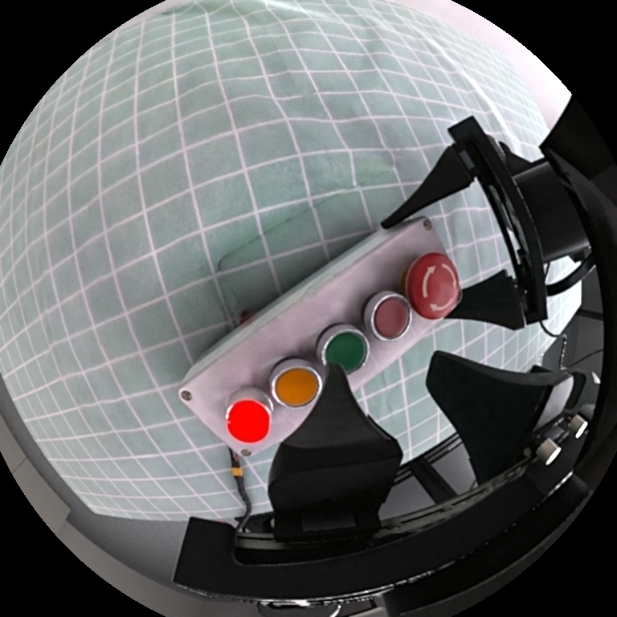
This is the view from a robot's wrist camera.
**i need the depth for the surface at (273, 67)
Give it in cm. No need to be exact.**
roughly 14 cm

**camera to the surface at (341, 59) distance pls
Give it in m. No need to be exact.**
roughly 0.15 m

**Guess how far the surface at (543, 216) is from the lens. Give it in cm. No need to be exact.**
roughly 7 cm

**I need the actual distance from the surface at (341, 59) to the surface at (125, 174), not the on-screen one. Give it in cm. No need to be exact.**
roughly 25 cm

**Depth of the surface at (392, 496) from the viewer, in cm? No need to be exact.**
roughly 34 cm

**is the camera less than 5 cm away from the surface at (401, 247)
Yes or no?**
no

